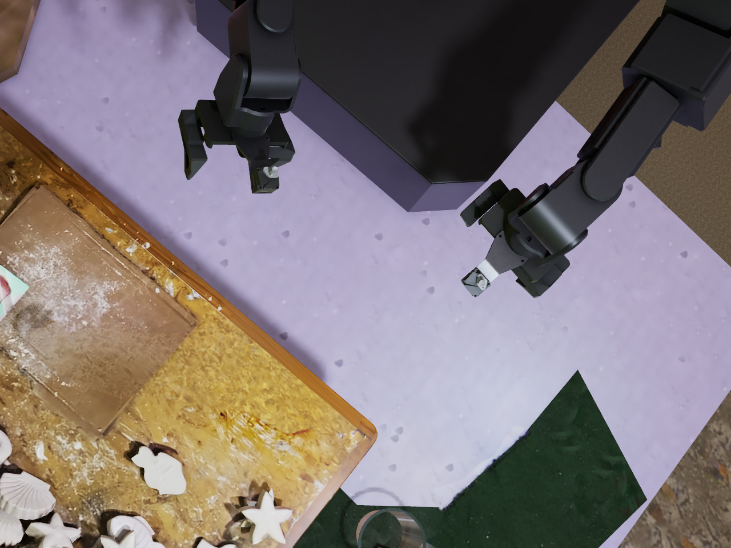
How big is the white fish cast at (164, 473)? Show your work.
Physical size: about 7.8 cm
Edge pixels: (137, 453), (185, 488)
Size in the image = sqrt((185 - 137)^2 + (488 - 453)^2) = 59 px
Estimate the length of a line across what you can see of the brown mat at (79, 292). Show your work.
Physical size: about 19.9 cm
Edge pixels: (18, 364), (117, 250)
Size in the image = sqrt((117 - 18)^2 + (364 - 250)^2) = 151 px
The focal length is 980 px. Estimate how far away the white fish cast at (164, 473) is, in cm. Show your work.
Depth = focal length * physical size / size in the image = 980 * 7.8 / 59 = 129.6 cm
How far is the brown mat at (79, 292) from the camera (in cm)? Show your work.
Depth = focal length * physical size / size in the image = 980 * 19.9 / 151 = 129.2 cm
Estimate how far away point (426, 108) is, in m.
1.52
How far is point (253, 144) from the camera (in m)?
1.14
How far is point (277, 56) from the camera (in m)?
1.08
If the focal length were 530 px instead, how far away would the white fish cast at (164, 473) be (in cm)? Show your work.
Depth = focal length * physical size / size in the image = 530 * 7.8 / 59 = 70.1 cm
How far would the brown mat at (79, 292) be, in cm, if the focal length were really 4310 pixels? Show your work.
Depth = focal length * physical size / size in the image = 4310 * 19.9 / 151 = 568.0 cm
